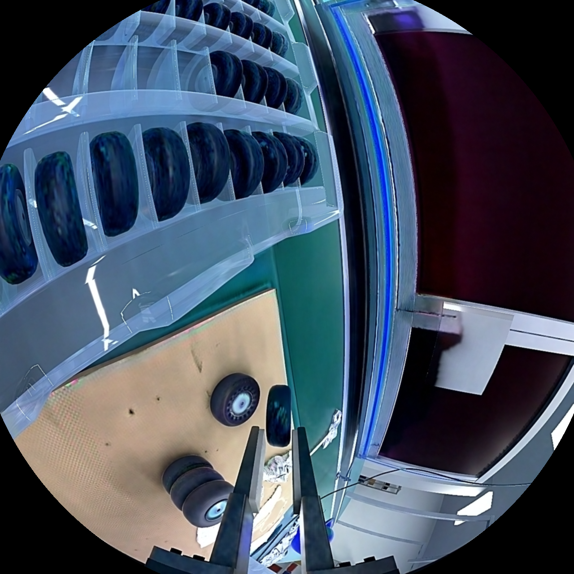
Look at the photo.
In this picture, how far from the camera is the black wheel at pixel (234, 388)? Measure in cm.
13.3 centimeters.
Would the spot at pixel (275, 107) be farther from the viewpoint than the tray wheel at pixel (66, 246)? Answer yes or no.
Yes.
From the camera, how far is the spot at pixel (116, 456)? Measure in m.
0.071 meters.
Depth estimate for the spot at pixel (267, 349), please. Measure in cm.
18.1 centimeters.
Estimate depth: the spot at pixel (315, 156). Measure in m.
0.142 meters.
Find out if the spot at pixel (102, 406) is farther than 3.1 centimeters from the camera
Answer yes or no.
Yes.
